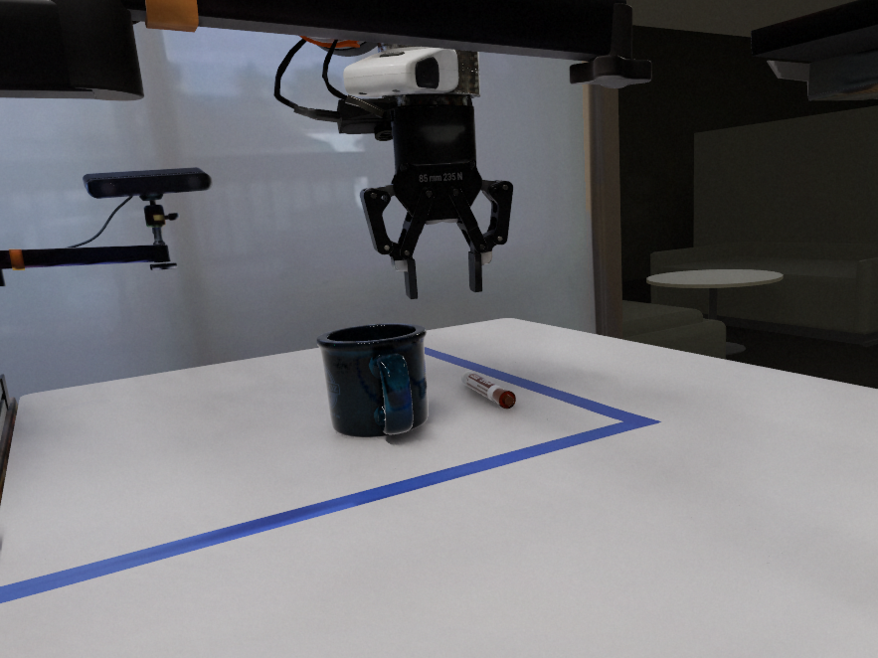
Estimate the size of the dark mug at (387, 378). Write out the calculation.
Physical size ≈ 9.4 cm
Endpoints: (326, 385), (426, 374)
Size in the image = √((426 - 326)² + (385 - 374)²) = 101 px
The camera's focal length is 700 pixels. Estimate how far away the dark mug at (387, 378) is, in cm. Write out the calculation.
Depth = focal length × physical size / size in the image = 700 × 9.4 / 101 = 65.1 cm
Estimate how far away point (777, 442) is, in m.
0.583
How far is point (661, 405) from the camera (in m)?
0.707
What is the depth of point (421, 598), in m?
0.382
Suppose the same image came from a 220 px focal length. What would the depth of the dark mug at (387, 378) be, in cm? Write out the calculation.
Depth = focal length × physical size / size in the image = 220 × 9.4 / 101 = 20.5 cm
